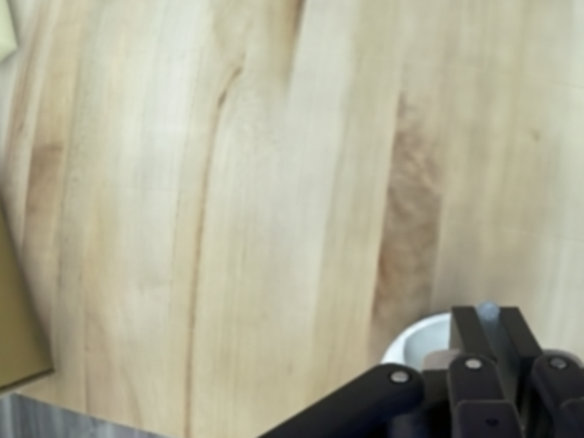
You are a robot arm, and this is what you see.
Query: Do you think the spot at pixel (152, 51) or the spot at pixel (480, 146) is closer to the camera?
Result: The spot at pixel (480, 146).
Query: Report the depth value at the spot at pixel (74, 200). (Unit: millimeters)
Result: 440 mm.
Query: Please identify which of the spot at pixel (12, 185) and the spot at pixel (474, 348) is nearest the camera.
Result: The spot at pixel (474, 348).
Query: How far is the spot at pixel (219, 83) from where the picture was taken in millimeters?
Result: 410 mm.
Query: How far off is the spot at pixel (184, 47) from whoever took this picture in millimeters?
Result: 420 mm.
